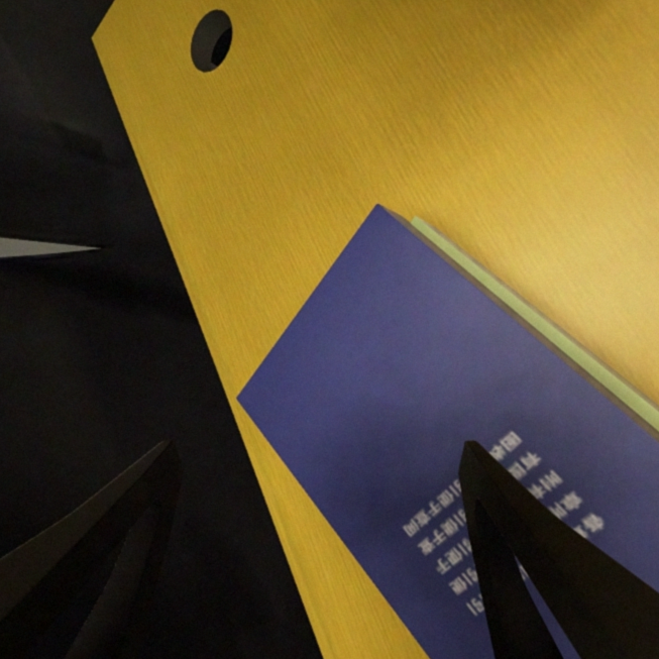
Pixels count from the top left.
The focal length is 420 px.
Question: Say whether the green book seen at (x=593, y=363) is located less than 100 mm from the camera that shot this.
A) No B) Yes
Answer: A

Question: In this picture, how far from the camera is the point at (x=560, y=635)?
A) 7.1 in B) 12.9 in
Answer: A

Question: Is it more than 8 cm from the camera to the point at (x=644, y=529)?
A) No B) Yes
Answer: B

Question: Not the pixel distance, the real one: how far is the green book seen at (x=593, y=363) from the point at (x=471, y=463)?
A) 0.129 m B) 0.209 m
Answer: A

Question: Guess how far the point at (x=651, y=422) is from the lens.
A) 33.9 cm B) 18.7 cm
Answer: B

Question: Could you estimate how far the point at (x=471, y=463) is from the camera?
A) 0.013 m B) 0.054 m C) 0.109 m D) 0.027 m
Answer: C

